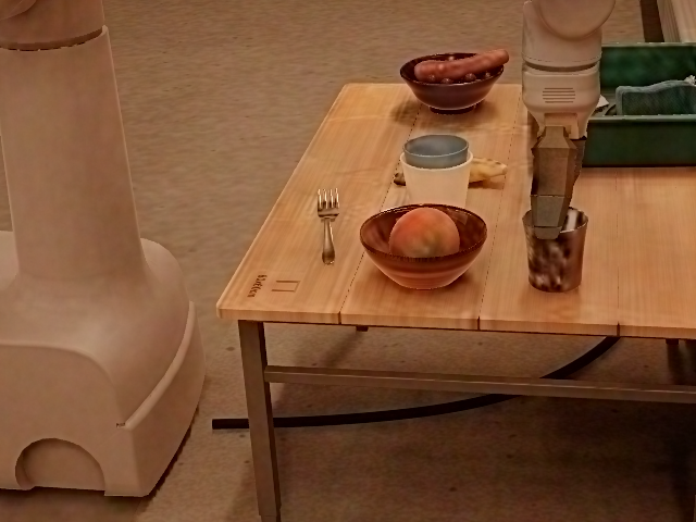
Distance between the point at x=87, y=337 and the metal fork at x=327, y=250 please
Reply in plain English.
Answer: Straight-line distance, the point at x=87, y=337 to the metal fork at x=327, y=250: 0.42 meters.
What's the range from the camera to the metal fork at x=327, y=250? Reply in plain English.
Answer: The z-distance from the camera to the metal fork at x=327, y=250 is 1.53 meters.
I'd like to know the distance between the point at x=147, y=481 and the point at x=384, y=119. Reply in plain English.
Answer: The estimated distance from the point at x=384, y=119 to the point at x=147, y=481 is 0.66 meters.
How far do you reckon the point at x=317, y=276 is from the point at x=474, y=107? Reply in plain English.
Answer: Between the point at x=317, y=276 and the point at x=474, y=107, the distance is 0.60 meters.
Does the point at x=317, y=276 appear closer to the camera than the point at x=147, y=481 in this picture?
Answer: yes
